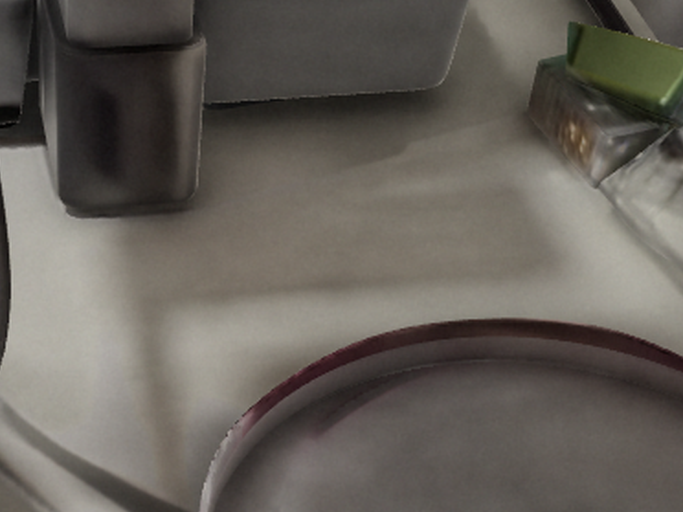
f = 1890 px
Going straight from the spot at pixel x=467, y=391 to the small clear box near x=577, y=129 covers 12.5 centimeters.
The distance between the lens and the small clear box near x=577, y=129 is 60.9 centimeters.
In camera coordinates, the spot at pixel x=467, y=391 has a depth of 52.1 centimeters.
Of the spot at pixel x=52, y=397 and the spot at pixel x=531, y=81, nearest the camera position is the spot at pixel x=52, y=397.
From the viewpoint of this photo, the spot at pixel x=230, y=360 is 52.6 centimeters away.
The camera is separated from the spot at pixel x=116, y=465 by 49.0 centimeters.
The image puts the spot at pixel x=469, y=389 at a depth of 52.1 centimeters.
